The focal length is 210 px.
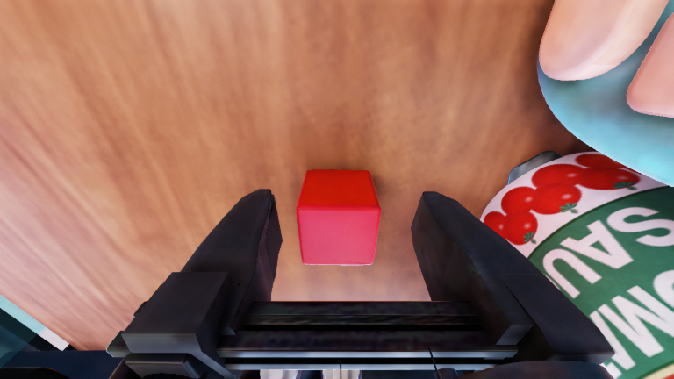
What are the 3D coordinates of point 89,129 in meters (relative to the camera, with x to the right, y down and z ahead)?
(-0.101, -0.025, 0.087)

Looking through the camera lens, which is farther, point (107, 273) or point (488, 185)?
point (107, 273)

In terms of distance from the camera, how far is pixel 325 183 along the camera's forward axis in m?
0.08

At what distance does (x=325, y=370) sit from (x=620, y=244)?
0.18 m

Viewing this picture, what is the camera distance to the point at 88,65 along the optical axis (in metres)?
0.07

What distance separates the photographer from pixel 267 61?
2.92 inches

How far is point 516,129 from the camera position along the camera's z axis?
0.09m

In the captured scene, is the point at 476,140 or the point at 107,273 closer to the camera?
the point at 476,140

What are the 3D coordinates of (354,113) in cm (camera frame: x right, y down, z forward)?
(0.7, -3.0, 8.3)

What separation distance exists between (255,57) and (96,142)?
8.0 cm

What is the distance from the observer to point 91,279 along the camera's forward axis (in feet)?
0.45

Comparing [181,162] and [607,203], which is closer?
[607,203]

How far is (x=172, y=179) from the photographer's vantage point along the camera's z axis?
0.324 ft

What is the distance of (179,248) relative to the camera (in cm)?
12.3

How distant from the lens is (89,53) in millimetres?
73

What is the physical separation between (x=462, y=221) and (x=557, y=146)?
69 millimetres

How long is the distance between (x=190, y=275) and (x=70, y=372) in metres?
0.26
